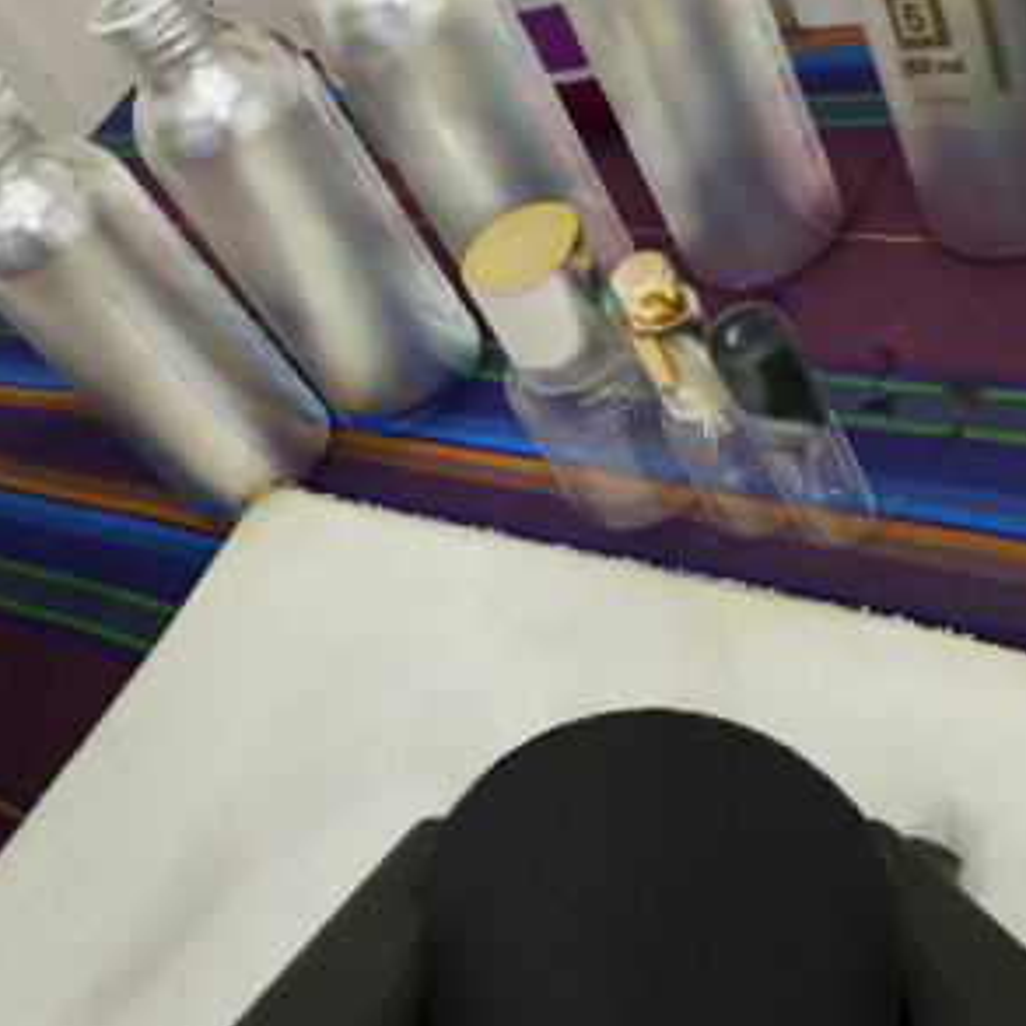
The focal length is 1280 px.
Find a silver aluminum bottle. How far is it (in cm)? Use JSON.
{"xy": [253, 418], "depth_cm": 39.9}
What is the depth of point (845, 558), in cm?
30.7
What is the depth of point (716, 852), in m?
0.07
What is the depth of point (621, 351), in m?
0.32
